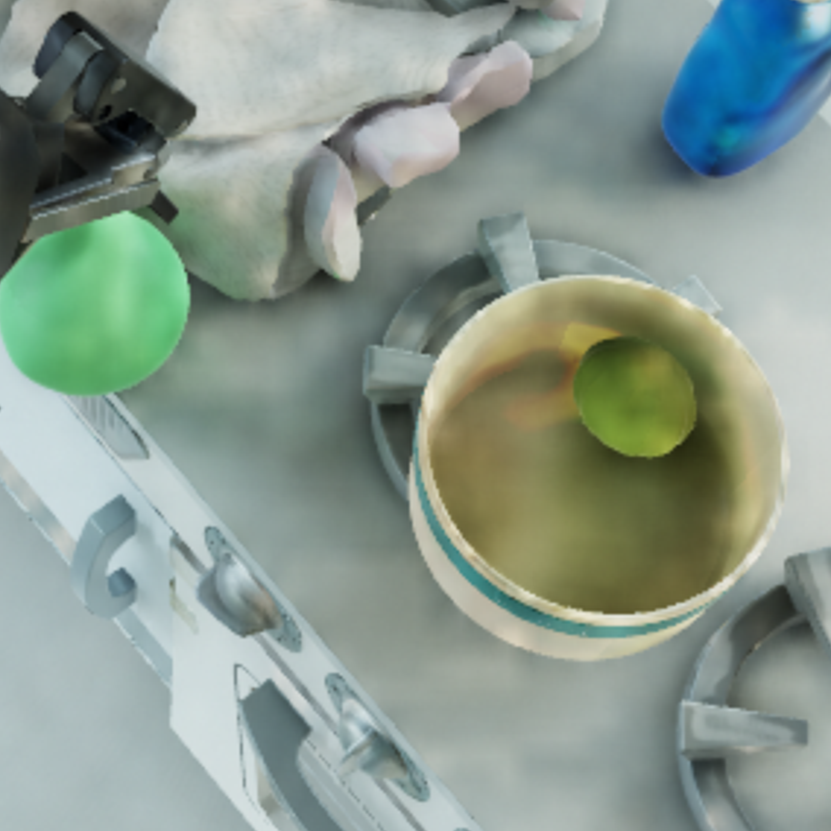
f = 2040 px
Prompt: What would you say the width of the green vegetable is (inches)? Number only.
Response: 1.7

